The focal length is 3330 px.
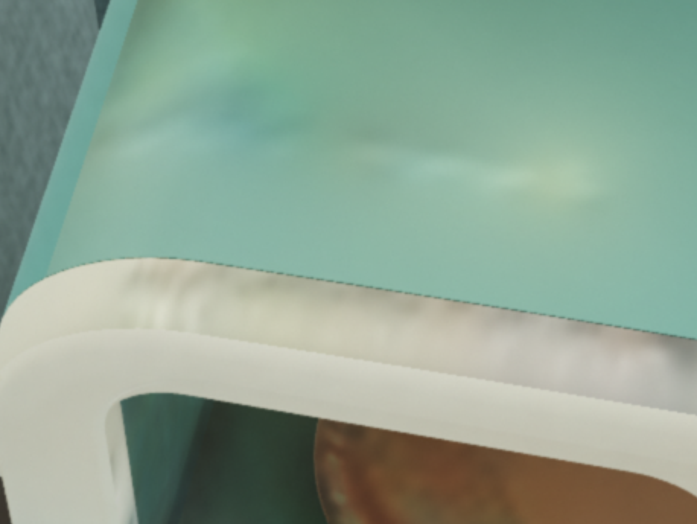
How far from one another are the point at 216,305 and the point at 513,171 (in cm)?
4.9

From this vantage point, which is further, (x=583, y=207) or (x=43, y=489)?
(x=43, y=489)

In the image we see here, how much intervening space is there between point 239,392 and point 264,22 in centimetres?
5.9

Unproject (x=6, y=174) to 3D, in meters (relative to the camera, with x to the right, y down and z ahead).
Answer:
(-0.074, -0.019, 0.724)

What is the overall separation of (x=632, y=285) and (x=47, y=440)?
96 mm

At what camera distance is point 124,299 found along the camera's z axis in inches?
19.05

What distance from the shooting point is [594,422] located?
18.65 inches

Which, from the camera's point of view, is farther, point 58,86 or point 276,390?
point 58,86

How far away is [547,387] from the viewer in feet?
1.55

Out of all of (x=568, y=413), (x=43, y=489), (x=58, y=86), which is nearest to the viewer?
(x=568, y=413)

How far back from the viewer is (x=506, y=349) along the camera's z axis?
473 millimetres

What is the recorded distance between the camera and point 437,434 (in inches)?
19.30

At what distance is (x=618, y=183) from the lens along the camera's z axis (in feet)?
1.60

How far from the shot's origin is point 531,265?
1.577 feet

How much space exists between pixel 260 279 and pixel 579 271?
4.6cm

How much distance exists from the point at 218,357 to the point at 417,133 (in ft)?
0.15

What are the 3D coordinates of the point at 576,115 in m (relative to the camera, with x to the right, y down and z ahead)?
(0.034, -0.022, 0.496)

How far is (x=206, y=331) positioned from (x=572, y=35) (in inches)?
2.93

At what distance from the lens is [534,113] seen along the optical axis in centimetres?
49.7

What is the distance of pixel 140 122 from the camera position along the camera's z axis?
19.88 inches

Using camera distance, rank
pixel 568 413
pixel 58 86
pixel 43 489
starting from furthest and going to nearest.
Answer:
1. pixel 58 86
2. pixel 43 489
3. pixel 568 413

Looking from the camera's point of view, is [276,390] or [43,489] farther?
[43,489]

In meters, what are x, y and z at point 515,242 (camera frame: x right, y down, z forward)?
(0.024, -0.003, 0.483)
